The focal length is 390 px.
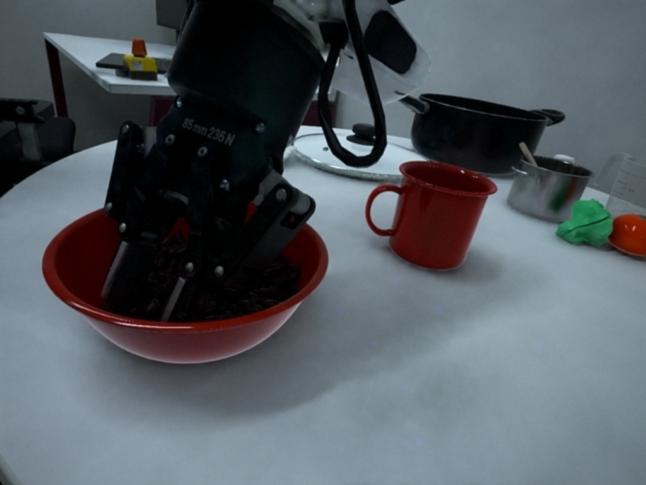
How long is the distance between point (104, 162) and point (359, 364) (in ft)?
1.43

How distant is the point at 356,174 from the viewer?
576 millimetres

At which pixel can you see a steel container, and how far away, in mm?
(541, 184), 526 mm

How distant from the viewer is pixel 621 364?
0.944ft

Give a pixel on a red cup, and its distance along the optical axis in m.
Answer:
[452, 197], 0.336 m

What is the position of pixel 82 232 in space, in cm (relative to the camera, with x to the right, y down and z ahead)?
(-15.2, -0.7, 24.7)

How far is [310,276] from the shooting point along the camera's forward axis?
25.2cm

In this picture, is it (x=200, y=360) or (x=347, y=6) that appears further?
(x=200, y=360)

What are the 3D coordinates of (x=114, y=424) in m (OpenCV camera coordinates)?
(-0.102, 0.089, 0.191)

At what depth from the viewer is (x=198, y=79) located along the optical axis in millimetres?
181

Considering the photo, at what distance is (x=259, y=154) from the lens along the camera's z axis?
192 mm

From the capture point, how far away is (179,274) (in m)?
0.26

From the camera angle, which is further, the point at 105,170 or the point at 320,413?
the point at 105,170

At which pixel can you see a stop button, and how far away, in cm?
(139, 71), 112.4 cm

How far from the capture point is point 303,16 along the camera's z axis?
18.7 cm

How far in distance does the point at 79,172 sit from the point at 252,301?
35.3 centimetres

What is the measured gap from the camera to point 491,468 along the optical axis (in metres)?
0.20

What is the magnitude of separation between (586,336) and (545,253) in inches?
5.98

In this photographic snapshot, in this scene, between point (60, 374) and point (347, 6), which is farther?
point (60, 374)

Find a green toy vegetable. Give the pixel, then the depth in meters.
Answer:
[598, 221], 0.462 meters

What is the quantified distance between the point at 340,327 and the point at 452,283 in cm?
13.2
